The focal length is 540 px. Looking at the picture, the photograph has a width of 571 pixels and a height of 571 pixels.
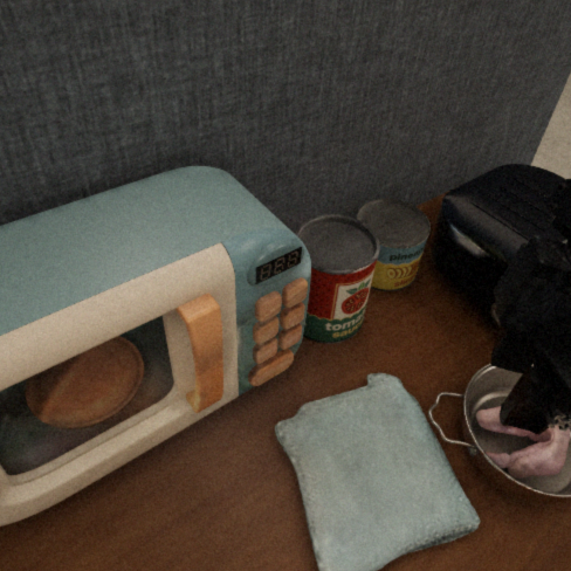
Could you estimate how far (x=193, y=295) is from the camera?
294mm

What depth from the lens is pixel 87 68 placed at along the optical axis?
11.28 inches

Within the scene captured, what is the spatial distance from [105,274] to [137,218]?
45 millimetres

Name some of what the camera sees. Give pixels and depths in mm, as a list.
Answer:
- light blue folded cloth [342, 447]: 371 mm

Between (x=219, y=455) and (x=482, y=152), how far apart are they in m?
0.44

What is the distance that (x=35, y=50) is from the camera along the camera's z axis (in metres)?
0.27

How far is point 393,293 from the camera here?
0.48 metres

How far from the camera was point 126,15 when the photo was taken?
0.28 metres

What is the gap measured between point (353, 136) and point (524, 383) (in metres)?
0.25

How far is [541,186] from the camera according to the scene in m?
0.50

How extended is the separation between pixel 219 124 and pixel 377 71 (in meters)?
0.14

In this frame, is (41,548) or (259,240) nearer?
(259,240)

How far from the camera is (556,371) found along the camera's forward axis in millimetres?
256

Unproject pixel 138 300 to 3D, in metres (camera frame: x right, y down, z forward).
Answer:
(-0.074, 0.007, 0.277)

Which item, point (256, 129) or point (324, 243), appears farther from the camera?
point (324, 243)

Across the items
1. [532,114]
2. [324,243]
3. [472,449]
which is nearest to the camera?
[472,449]

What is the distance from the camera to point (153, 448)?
0.38m

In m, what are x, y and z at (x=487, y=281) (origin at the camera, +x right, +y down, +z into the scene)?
(0.168, -0.003, 0.439)
